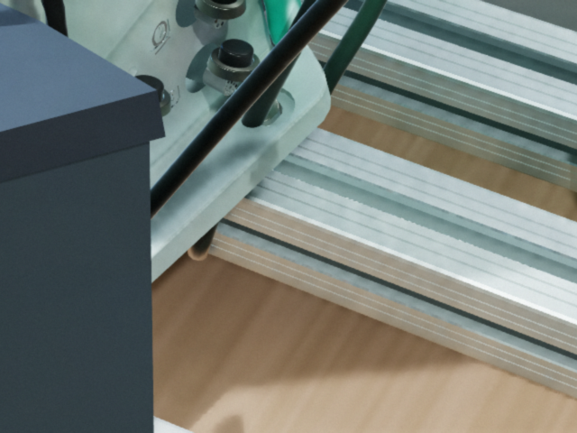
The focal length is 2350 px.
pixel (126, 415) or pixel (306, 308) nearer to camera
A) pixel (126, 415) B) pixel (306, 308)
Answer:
A)
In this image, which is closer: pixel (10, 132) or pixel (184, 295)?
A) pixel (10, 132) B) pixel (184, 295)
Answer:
A)
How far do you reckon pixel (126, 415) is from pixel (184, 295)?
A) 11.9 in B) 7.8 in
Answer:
B)
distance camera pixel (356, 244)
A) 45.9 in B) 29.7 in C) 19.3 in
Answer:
B)
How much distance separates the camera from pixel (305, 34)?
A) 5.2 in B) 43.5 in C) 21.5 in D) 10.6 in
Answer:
C)
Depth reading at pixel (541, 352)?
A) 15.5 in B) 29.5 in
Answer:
B)
